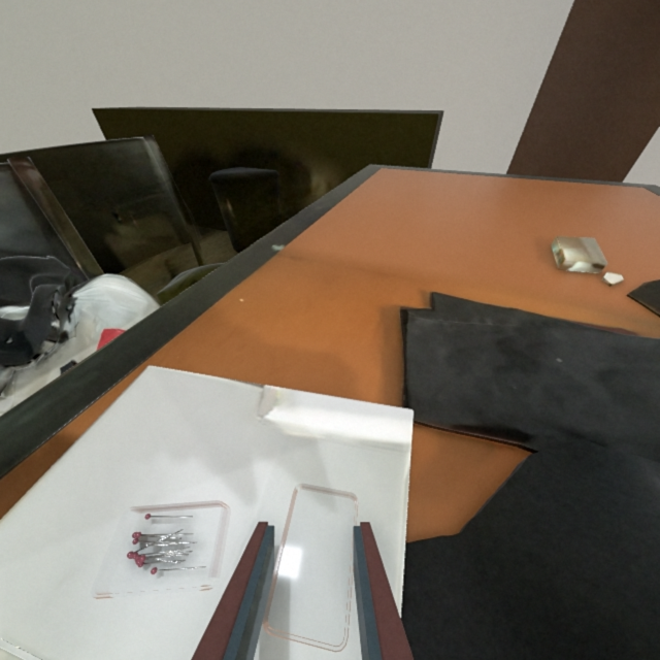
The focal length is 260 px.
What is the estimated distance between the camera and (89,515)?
0.139m

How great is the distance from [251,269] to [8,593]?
0.395 meters

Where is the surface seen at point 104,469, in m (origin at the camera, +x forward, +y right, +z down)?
(0.155, -0.134, 0.083)

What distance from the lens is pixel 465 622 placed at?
0.467 ft

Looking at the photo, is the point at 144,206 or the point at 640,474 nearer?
the point at 640,474

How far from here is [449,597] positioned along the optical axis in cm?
14.9

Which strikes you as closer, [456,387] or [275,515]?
[275,515]

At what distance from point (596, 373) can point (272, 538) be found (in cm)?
34.4

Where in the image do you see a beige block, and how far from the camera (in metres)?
(587,251), 0.451 metres

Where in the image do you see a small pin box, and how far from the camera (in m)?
(123, 558), 0.123 m

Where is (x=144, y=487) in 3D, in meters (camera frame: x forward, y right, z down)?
(0.148, -0.106, 0.090)

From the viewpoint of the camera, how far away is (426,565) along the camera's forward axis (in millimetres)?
159

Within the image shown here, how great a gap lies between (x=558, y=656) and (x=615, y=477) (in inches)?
4.48

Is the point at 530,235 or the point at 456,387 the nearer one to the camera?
the point at 456,387

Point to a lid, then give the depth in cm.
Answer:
[304,555], 11.4 cm

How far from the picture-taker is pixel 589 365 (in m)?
0.279

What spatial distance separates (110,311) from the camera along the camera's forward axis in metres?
0.401

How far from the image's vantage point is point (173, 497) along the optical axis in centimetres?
14.5

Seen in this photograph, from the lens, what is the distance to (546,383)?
25.9 centimetres

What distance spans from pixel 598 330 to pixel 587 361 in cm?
7.5
